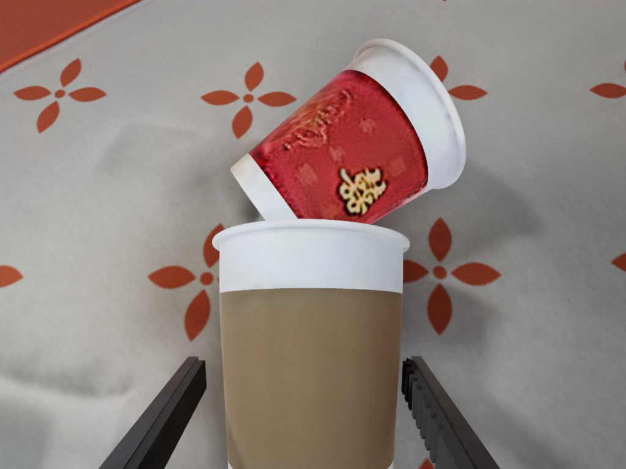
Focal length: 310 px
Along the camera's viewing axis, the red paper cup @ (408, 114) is 0.113 meters out.
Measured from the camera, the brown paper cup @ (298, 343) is 0.088 meters away.
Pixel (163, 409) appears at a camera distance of 0.089 meters.
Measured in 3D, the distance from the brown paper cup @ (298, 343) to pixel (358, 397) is 0.023 meters.
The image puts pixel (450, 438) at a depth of 0.078 meters.
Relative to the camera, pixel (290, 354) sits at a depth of 0.088 meters.
